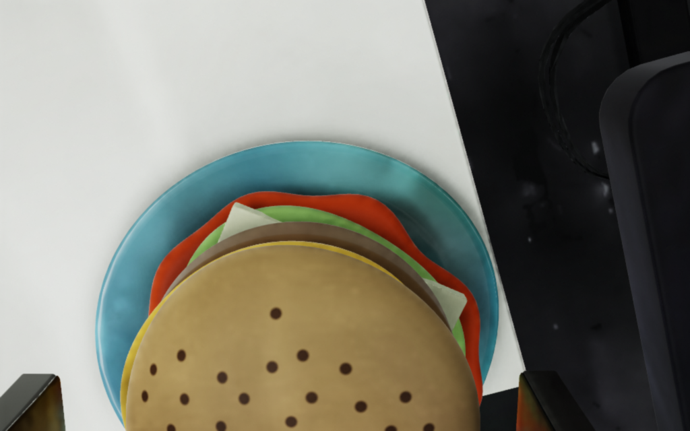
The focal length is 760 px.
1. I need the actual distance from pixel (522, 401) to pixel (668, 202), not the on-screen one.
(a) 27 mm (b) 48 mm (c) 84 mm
(c) 84 mm
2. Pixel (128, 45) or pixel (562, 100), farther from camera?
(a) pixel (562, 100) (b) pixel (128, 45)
(a) pixel (562, 100)
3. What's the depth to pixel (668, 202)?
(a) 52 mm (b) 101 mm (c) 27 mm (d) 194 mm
(d) 194 mm
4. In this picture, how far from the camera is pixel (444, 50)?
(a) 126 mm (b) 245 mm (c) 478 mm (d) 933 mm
(d) 933 mm
